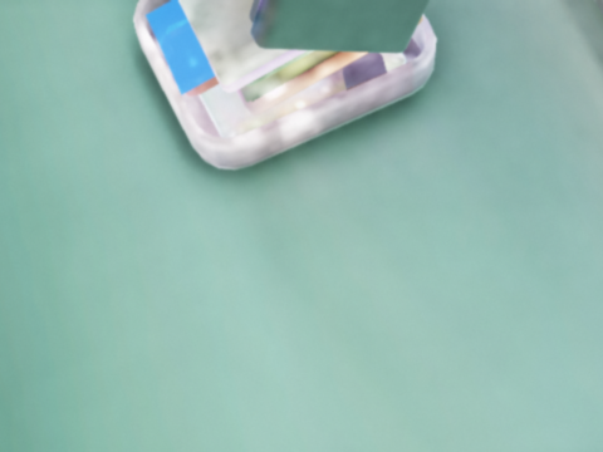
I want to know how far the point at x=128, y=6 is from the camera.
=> 0.176 metres.
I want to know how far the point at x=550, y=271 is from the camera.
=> 0.143 metres.
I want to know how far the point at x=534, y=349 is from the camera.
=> 0.137 metres.
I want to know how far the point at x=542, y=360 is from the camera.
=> 0.136 metres.
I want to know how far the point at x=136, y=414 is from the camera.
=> 0.136 metres.
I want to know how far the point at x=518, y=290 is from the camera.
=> 0.142 metres.
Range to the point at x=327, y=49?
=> 0.136 metres.
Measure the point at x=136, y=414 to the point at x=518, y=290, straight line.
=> 0.061 metres.
